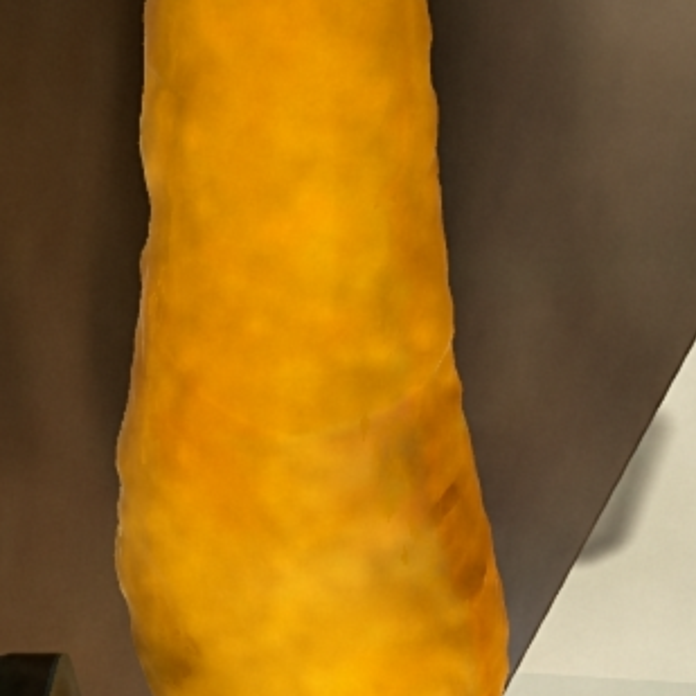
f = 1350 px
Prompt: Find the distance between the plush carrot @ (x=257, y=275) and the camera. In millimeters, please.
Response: About 112 mm.

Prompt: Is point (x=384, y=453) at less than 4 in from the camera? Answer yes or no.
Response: no

